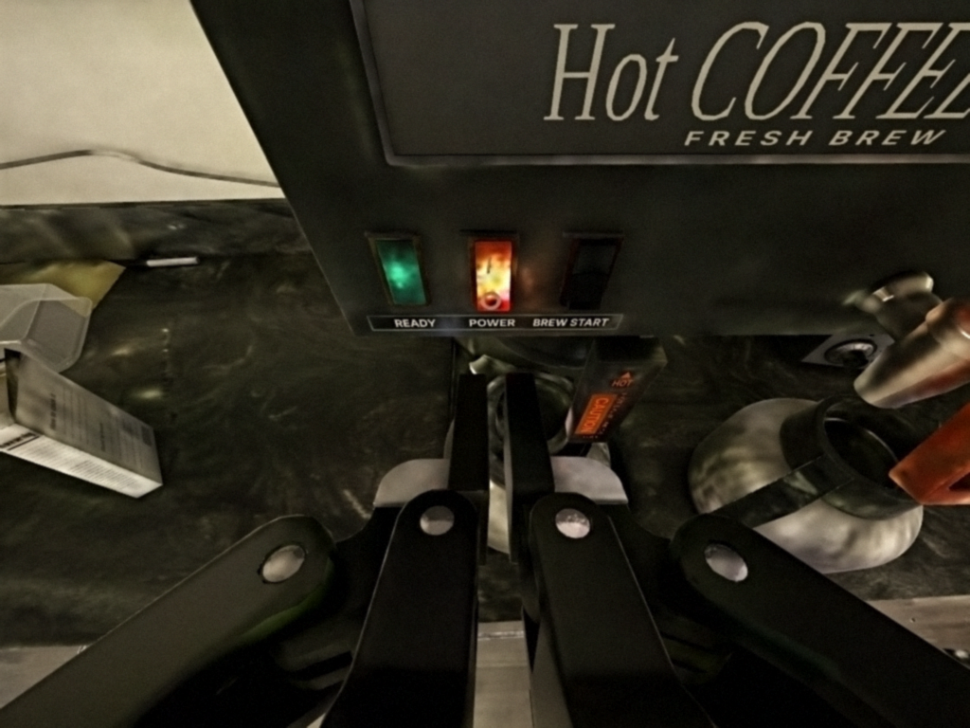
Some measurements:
Does the direction the gripper faces take it within 30 millimetres of the spot at x=349, y=191? Write 1 for yes and 0 for no.

0

How far to the side of the end effector does the spot at x=273, y=508 lie?

left: 252 millimetres

What move do the gripper fingers need, in their own frame, to reach the spot at x=697, y=260?

right: 62 millimetres; up: 31 millimetres; forward: 32 millimetres

How far to go forward till I'm level with the spot at x=273, y=508?

203 millimetres

I need the approach-axis distance from the fingertips to the spot at x=349, y=191.

22 millimetres

